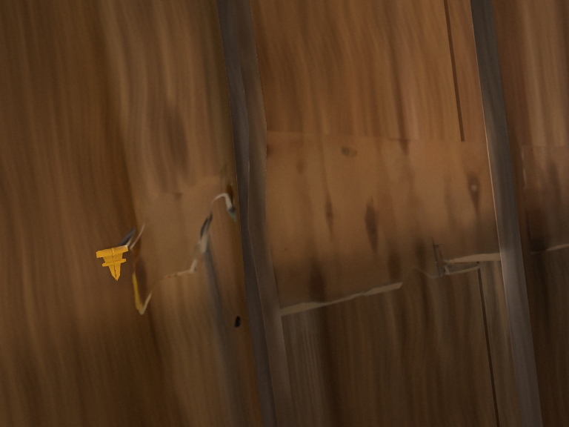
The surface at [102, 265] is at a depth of 14.4ft.
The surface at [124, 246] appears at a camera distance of 14.4ft.
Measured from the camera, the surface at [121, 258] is 14.4ft away.
